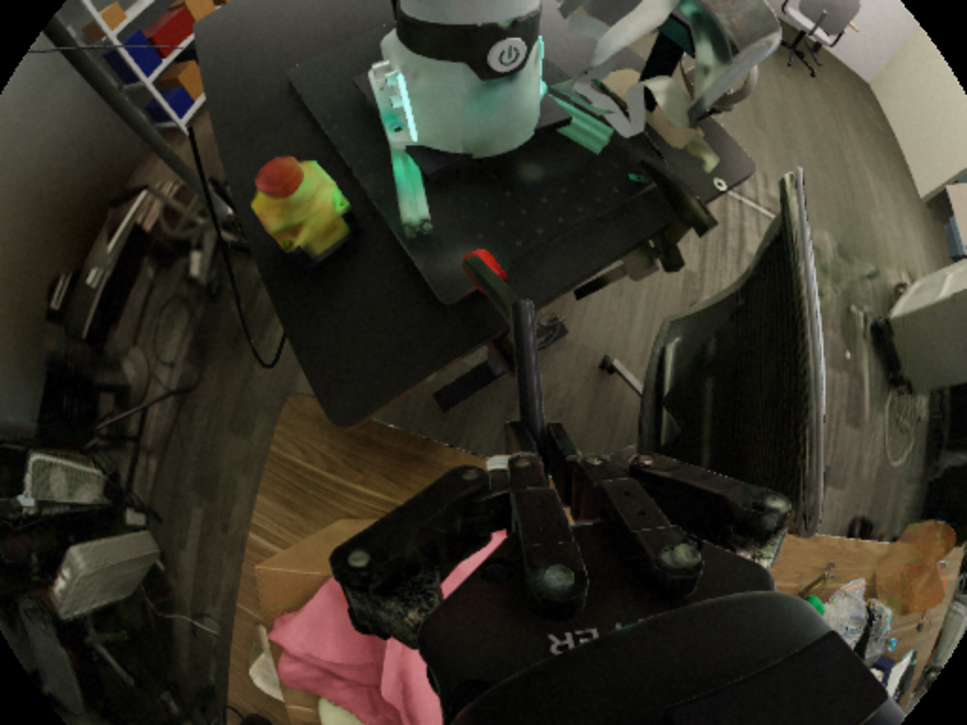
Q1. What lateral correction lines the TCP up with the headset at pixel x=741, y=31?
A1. For the headset at pixel x=741, y=31: 8 inches right.

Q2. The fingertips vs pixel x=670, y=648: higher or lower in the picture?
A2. The fingertips are higher in the picture.

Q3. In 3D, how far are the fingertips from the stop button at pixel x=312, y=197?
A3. I estimate 11 inches.

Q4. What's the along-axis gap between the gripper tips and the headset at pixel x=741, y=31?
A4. About 3 inches.

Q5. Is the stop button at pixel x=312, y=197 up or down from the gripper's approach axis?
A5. It's up.

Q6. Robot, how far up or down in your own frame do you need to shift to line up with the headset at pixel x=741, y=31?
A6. Just 13 inches up.

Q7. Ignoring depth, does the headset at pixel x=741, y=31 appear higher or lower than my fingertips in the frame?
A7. The headset at pixel x=741, y=31 is higher in the frame.

